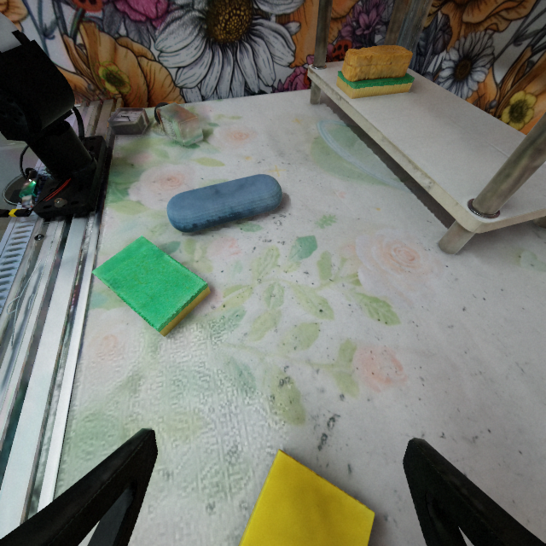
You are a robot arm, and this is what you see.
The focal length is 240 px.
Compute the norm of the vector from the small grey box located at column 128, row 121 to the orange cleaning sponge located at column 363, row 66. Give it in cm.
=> The distance is about 43.0cm.
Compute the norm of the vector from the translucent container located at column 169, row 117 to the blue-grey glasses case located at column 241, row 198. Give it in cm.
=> The distance is about 25.5cm.
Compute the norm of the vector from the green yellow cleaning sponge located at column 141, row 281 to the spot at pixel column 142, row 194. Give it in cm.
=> The distance is about 18.5cm.
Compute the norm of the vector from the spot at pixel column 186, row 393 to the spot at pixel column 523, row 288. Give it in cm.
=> The distance is about 38.7cm.
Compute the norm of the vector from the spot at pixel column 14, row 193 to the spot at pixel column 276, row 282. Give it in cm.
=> The distance is about 49.4cm.
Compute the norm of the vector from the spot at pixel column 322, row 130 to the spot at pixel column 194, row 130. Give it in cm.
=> The distance is about 25.2cm.
